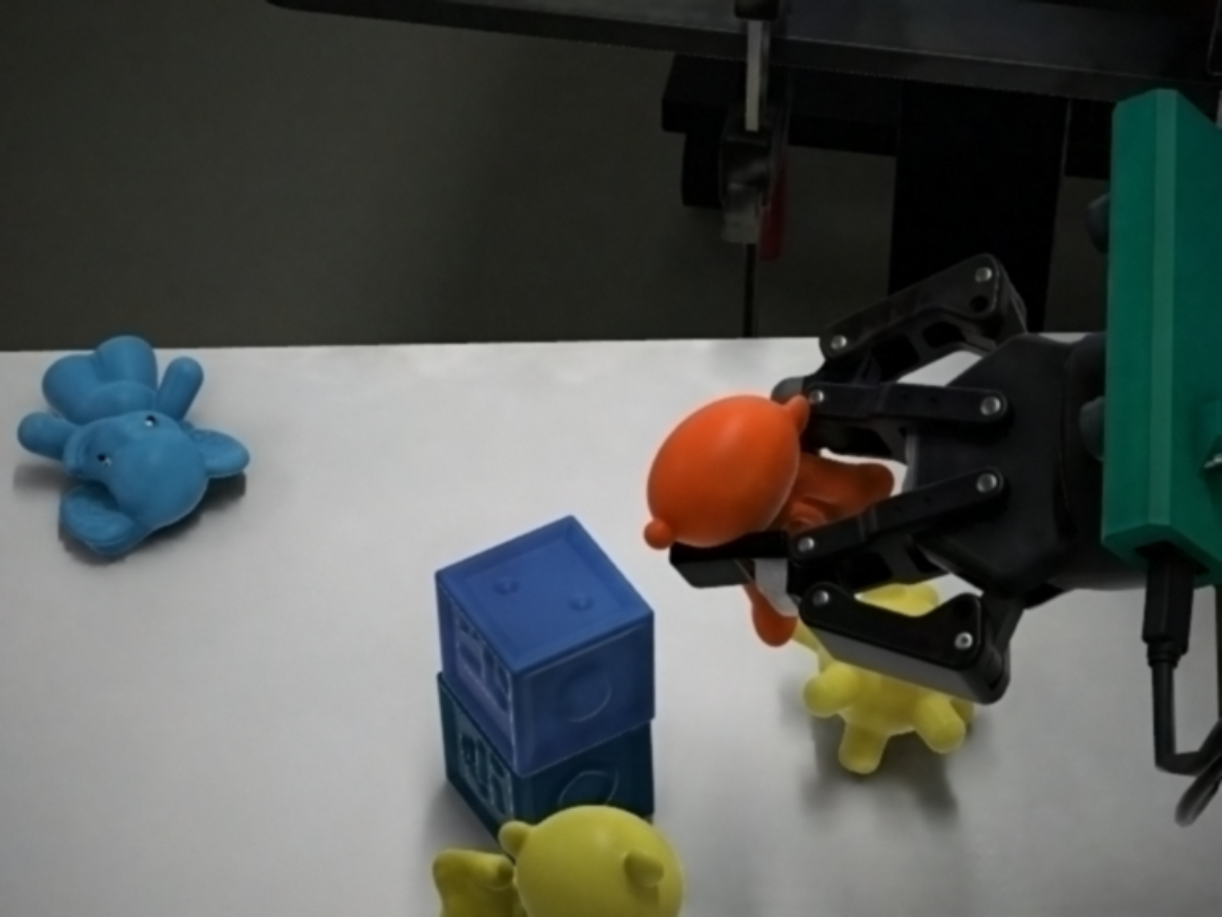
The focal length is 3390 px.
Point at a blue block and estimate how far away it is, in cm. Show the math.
Position in the image: (529, 645)
Endpoints: (503, 543), (593, 746)
Span in pixels = √((593 − 503)² + (746 − 543)²) = 222 px
Real span ≈ 7.4 cm
Distance = focal length × real span ÷ span in pixels = 3390 × 7.4 ÷ 222 = 113.0 cm
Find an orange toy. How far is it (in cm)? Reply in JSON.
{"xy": [723, 499], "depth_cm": 98.4}
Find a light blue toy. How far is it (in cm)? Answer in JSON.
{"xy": [131, 484], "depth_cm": 125.5}
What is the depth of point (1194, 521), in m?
0.853
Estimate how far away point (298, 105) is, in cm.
248.2
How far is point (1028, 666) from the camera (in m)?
1.224
